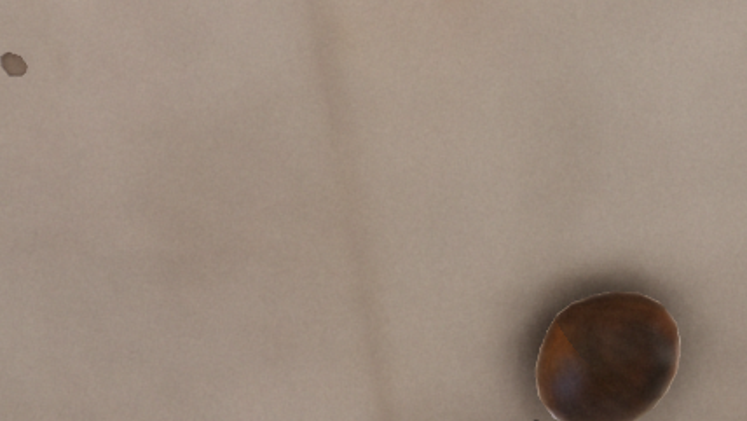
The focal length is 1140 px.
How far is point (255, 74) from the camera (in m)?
0.204
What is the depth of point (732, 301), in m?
0.225
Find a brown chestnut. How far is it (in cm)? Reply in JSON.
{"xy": [620, 345], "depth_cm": 20.7}
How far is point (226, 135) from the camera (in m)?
0.207
